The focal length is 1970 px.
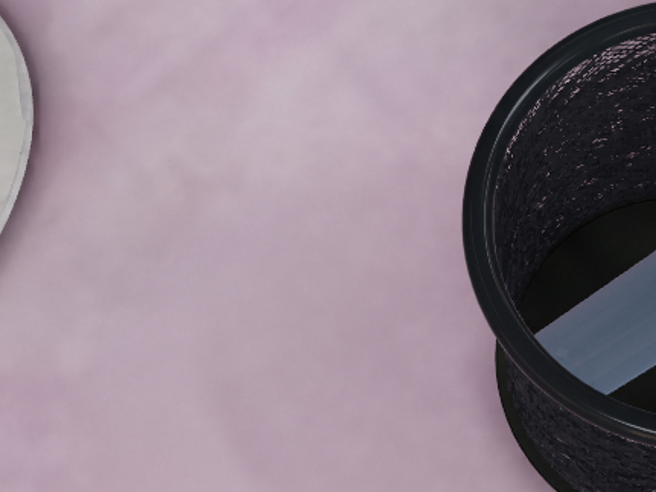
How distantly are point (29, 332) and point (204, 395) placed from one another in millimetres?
47

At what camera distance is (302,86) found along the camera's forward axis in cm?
49.4

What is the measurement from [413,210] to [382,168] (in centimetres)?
1.4

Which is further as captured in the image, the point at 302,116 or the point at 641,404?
the point at 302,116

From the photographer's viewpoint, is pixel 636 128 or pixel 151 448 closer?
pixel 636 128

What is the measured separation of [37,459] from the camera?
469 millimetres

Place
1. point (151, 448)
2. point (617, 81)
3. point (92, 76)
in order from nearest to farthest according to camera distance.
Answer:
point (617, 81) < point (151, 448) < point (92, 76)

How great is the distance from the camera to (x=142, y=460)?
46.6 centimetres

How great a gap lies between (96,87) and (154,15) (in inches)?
0.95

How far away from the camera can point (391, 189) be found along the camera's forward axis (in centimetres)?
48.2

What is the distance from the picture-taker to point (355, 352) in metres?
0.468

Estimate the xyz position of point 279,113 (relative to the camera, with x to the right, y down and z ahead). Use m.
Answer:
(-0.012, -0.033, 0.492)

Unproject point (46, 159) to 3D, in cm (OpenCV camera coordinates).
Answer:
(-7.1, -2.2, 49.6)

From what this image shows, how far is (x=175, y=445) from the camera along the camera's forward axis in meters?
0.466

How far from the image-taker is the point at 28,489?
18.37 inches

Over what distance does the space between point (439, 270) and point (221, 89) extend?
0.074 m

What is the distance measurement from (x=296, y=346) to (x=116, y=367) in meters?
0.044

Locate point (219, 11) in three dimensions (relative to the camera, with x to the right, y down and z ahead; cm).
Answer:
(-2.8, -6.0, 50.4)

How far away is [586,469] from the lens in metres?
0.423

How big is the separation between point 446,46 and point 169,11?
72 mm

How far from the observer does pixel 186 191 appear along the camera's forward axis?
19.22 inches

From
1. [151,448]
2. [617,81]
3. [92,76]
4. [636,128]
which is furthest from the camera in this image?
[92,76]

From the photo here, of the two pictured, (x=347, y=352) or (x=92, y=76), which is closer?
(x=347, y=352)
